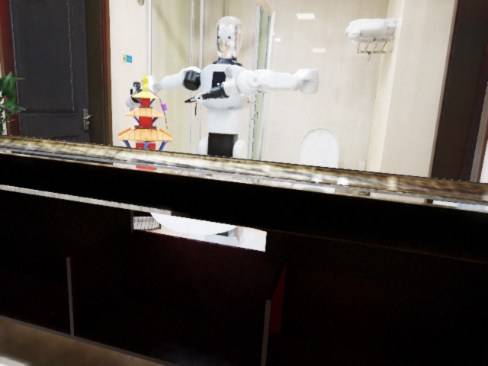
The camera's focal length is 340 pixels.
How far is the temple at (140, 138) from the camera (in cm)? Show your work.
True span ≈ 24.2 cm
Opposite edges: (119, 136), (172, 141)
Apparent span = √((172 - 119)² + (141 - 136)²) = 53 px
Depth = focal length × true span / apparent span = 340 × 24.2 / 53 = 155.2 cm
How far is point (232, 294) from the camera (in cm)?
147.8
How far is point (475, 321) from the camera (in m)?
1.22
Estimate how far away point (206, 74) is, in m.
1.91
